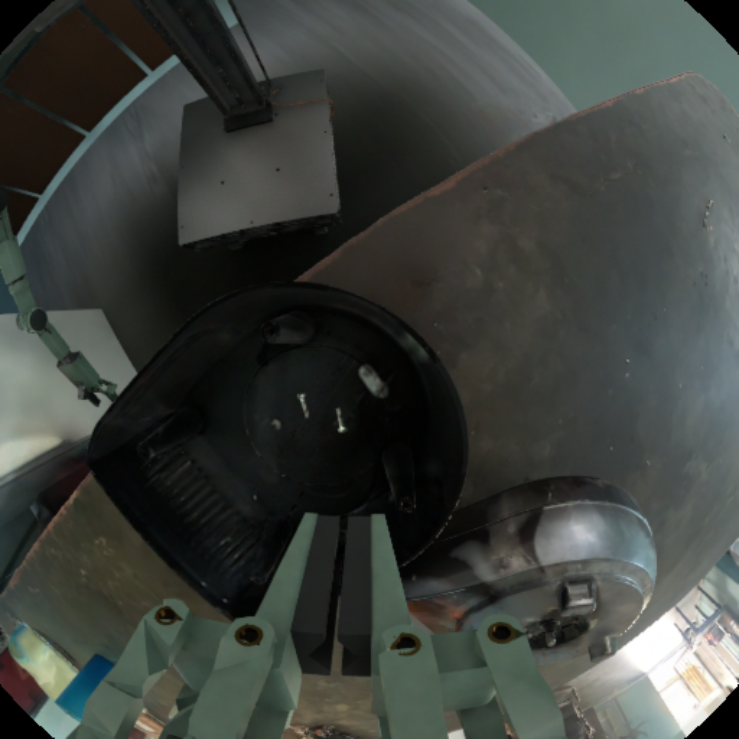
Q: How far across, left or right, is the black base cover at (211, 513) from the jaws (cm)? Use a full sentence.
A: Compared with the fingertips, the black base cover sits off to the side by 9.0cm left.
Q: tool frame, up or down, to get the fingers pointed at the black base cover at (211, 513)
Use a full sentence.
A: To aim directly at the black base cover at (211, 513), the end effector must shift, in its own frame, down.
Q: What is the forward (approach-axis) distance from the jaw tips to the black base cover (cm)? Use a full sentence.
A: Moving straight along its axis, the tool tip reaches the level of the black base cover after 6.9cm.
